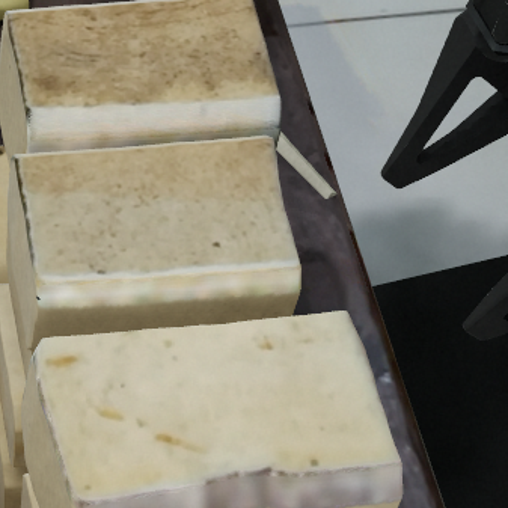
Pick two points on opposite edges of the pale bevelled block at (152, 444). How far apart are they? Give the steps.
Actual size ≈ 16.1 cm
Edge pixels: (25, 461), (385, 414)
Size in the image = √((385 − 25)² + (461 − 414)²) = 363 px
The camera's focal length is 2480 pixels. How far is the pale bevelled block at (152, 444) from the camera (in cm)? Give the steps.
Distance from the camera = focal length × actual size ÷ size in the image = 2480 × 16.1 ÷ 363 = 110.0 cm
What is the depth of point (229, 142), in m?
1.195
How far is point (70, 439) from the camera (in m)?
1.074
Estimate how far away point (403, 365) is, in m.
2.020
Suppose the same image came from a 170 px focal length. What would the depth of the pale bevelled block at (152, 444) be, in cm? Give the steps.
Distance from the camera = focal length × actual size ÷ size in the image = 170 × 16.1 ÷ 363 = 7.5 cm
